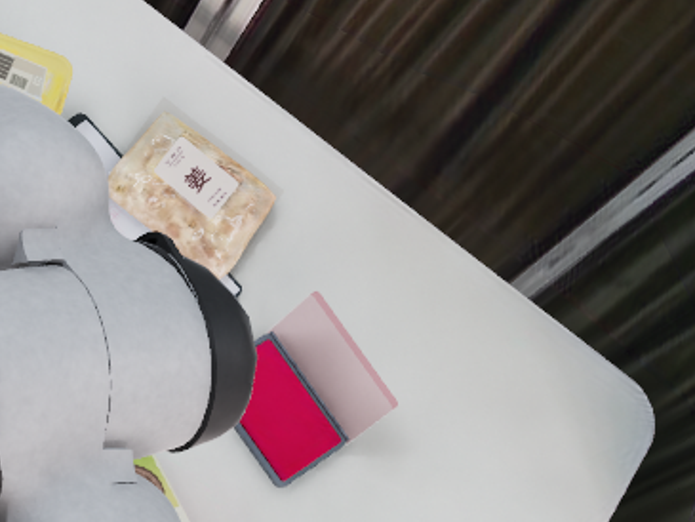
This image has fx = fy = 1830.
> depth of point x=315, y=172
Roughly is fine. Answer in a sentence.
Point x=315, y=172 is at a depth of 1.8 metres.
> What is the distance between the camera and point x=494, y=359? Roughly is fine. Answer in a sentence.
Measured from the camera, point x=494, y=359 is 1.8 metres away.
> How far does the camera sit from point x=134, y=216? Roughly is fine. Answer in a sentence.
Point x=134, y=216 sits 1.7 metres from the camera.
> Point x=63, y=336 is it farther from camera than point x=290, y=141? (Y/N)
N
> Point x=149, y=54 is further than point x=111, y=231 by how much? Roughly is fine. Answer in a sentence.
Behind point x=111, y=231, at a greater camera distance, sits point x=149, y=54, by 0.7 metres.
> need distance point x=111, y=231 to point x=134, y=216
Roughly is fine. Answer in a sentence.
Going straight from point x=111, y=231 to point x=134, y=216 covers 0.7 metres.
